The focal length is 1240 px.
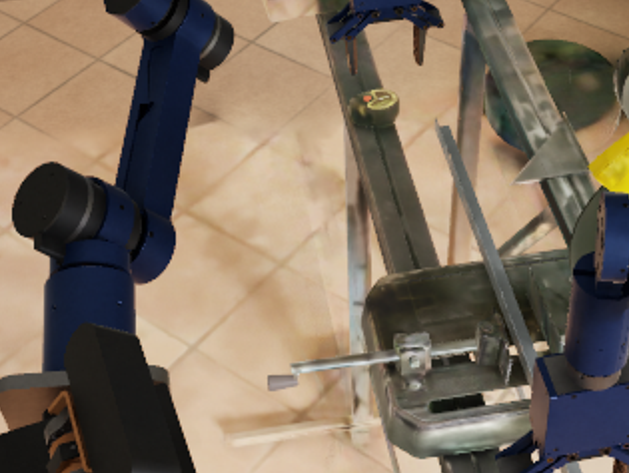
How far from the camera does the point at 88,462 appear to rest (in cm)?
89.5

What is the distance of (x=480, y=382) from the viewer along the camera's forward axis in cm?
143.6

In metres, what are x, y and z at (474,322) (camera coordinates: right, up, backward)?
(0.193, -0.103, -1.498)

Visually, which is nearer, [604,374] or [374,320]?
[604,374]

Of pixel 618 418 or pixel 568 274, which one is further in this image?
pixel 568 274

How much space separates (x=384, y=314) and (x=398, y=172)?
0.323 m

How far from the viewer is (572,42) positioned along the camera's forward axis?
3.370 meters

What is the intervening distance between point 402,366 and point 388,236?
0.292 meters

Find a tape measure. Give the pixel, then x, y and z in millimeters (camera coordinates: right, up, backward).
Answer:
(386, 112), at (107, 184, -1828)

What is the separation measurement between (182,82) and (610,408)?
0.693m

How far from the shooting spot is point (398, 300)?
1.528 m

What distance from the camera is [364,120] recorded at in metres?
1.838

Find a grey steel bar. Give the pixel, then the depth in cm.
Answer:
(528, 358), 145.3 cm

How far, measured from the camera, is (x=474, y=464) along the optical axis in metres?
1.427

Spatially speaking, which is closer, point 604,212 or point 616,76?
point 604,212

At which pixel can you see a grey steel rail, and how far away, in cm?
(504, 38), 198.4 cm

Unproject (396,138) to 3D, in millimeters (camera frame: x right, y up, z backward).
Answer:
(121, 145, -1828)

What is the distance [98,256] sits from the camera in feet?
4.222

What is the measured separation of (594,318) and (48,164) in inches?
25.62

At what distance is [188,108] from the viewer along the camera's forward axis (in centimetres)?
145.4
